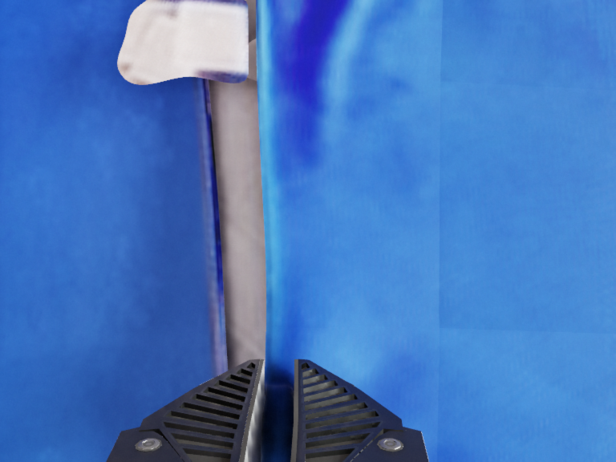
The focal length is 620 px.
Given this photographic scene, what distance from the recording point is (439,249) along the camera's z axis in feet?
0.723

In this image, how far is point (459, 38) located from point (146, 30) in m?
0.114

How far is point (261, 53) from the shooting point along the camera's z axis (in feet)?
0.711

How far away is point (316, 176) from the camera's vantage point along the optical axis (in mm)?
213

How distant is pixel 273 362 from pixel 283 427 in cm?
2.4

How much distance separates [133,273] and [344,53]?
0.381 ft

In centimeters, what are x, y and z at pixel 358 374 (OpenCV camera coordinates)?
(1.6, 4.7, 20.3)

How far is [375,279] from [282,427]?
0.210 feet

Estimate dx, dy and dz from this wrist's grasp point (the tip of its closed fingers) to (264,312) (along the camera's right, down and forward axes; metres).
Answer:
(-0.009, -0.019, 0.062)

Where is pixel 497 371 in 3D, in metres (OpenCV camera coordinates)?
(0.066, 0.049, 0.217)

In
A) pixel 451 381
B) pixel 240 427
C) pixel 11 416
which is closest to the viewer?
pixel 240 427

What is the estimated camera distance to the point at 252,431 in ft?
0.490

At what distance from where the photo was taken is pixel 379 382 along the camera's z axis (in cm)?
20.7

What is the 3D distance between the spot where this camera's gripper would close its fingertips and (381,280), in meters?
0.056

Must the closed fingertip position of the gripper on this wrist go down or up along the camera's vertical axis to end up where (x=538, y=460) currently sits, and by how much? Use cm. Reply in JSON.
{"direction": "down", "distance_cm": 2.9}

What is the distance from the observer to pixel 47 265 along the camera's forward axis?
0.796 feet

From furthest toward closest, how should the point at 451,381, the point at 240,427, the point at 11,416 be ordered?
1. the point at 11,416
2. the point at 451,381
3. the point at 240,427

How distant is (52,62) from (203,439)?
0.176 m

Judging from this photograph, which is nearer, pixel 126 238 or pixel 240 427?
pixel 240 427

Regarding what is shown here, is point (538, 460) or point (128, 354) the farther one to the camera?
point (128, 354)

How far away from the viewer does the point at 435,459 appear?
212 millimetres

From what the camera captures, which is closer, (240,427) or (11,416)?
(240,427)

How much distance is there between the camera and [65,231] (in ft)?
0.801

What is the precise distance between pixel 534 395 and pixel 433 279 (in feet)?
0.178

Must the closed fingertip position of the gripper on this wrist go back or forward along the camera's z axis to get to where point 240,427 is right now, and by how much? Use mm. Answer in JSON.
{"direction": "back", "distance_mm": 40}

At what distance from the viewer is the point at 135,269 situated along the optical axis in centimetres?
24.3

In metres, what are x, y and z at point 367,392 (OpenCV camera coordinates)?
(0.020, 0.053, 0.205)
